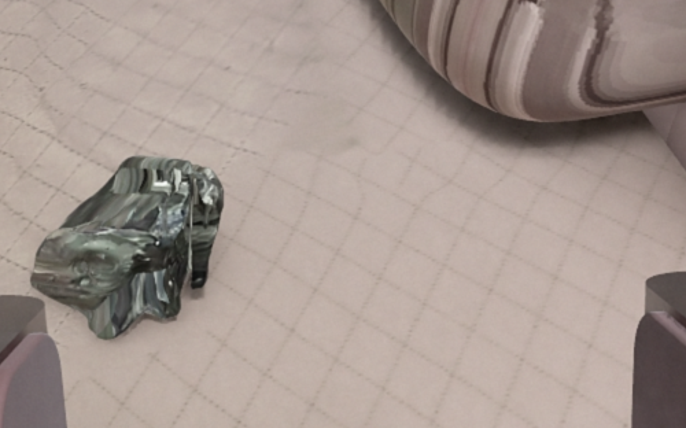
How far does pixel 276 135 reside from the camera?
0.638m

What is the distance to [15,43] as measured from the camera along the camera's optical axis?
69.7 cm

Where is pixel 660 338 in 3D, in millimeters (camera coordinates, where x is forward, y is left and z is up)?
(117, -45, -18)

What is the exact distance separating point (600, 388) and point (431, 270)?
13.2 cm

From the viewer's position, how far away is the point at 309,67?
68.6 centimetres

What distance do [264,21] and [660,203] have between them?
363mm

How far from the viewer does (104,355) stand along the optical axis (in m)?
0.518

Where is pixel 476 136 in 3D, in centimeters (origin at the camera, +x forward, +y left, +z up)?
(64.0, -10.4, 6.1)

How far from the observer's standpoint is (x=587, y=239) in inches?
22.71

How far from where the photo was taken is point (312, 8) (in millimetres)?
731

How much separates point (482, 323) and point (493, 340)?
1.4 cm

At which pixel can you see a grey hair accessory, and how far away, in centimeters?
(148,222), 50.2 centimeters

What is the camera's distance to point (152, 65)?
2.243 ft

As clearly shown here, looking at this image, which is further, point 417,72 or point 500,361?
point 417,72

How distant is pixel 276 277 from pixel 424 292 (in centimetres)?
10.1

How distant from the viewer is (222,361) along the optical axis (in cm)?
51.6

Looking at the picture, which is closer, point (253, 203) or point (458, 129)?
point (253, 203)

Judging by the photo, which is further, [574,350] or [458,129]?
[458,129]
